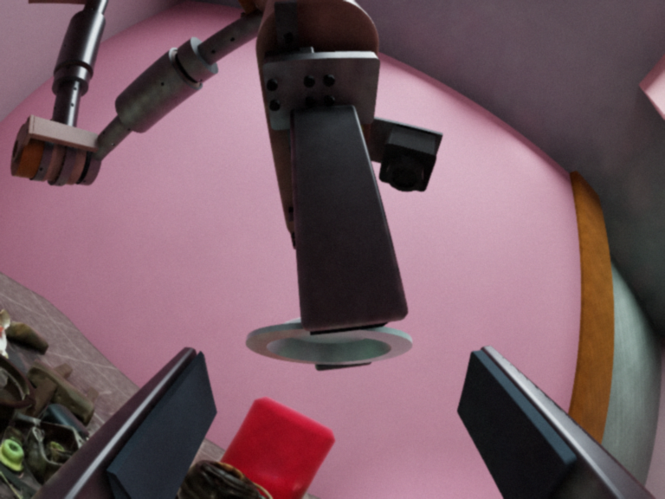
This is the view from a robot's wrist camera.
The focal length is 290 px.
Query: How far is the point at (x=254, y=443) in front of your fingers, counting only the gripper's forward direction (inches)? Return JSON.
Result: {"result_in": 9.8}
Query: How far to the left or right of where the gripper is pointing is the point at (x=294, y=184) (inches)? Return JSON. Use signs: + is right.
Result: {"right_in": -0.5}
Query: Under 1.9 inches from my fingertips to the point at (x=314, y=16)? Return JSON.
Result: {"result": false}
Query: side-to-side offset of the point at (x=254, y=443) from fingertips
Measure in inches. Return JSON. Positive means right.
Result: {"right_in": -4.8}
